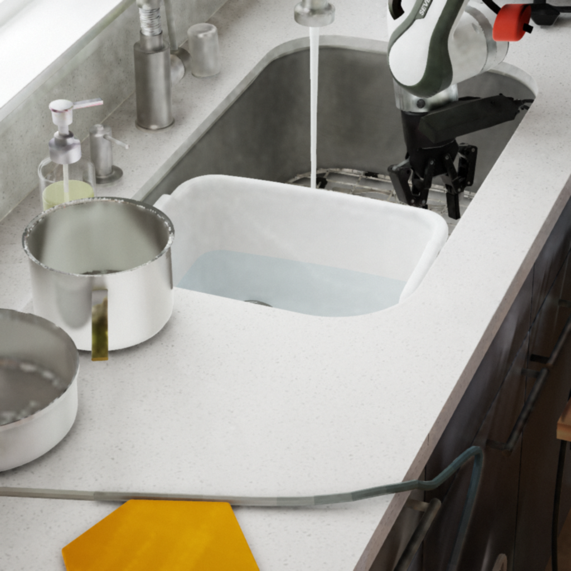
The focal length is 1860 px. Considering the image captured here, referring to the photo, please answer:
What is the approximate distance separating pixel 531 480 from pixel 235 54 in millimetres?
749

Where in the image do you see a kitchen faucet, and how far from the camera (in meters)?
(150, 118), 2.485 meters

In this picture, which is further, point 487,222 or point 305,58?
point 305,58

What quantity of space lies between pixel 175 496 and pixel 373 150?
1095 millimetres

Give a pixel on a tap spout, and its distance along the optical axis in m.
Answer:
[305,11], 2.377 m

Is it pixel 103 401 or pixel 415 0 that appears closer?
pixel 103 401

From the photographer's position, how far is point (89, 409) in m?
1.979

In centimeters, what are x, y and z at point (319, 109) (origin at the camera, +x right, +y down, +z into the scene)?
(5.2, -26.6, 281.0)

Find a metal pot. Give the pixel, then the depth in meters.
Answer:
(107, 301), 2.017 meters

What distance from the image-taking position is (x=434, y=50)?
2390 mm

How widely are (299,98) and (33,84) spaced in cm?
62.6

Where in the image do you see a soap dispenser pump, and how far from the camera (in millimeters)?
(67,149), 2157 millimeters

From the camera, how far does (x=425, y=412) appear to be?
1967 mm

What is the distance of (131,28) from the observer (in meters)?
2.557

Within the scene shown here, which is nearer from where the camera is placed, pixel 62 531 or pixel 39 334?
pixel 62 531

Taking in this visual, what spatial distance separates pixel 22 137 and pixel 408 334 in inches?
22.63

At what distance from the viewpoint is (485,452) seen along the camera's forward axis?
7.655 ft

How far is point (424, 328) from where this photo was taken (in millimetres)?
2098

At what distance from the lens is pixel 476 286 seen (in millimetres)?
2169

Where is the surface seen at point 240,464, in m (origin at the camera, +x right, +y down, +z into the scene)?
(-0.046, 0.182, 1.897)

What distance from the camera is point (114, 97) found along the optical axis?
254.6 centimetres

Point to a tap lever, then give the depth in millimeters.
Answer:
(175, 52), 2530 millimeters

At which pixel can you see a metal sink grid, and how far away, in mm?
(323, 181), 2807 mm
